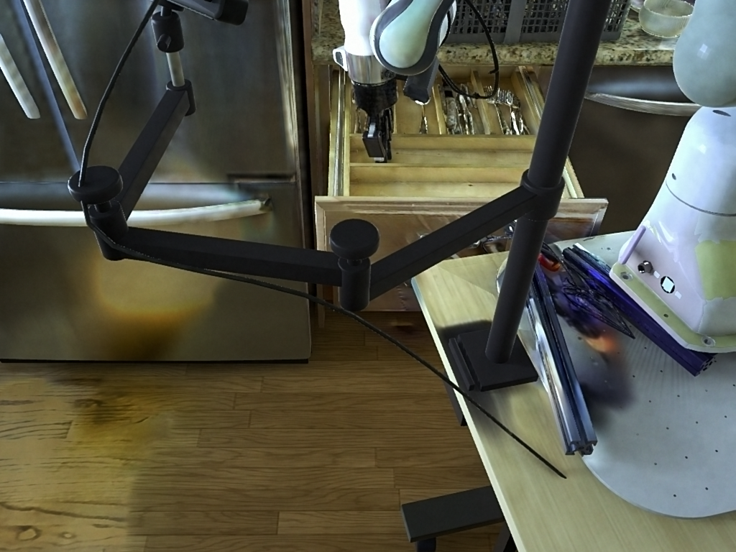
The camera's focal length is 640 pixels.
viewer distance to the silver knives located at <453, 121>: 128cm
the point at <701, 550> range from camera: 67cm
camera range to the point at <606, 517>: 70cm
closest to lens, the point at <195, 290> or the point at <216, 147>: The point at <216, 147>
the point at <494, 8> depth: 130cm
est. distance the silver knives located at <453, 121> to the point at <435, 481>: 89cm
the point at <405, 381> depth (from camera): 182cm
